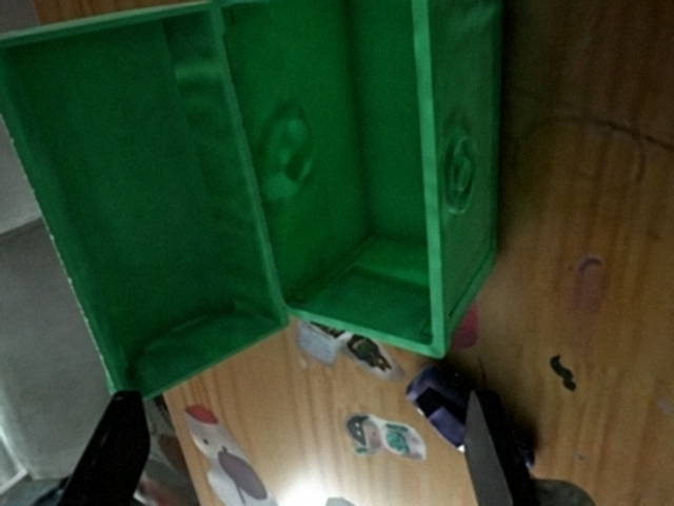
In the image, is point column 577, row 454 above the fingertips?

No.

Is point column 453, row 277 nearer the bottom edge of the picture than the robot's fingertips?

No.

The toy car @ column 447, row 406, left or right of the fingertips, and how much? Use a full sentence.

The left/right gap between the gripper fingers and the toy car @ column 447, row 406 measures 66 millimetres right.

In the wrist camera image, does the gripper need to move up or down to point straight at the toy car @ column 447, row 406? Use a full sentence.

To face the toy car @ column 447, row 406 head-on, the arm should shift in its camera frame down.

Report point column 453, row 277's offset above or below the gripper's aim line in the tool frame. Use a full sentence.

Relative to where the jaws point in the wrist view, point column 453, row 277 is 3 millimetres up.

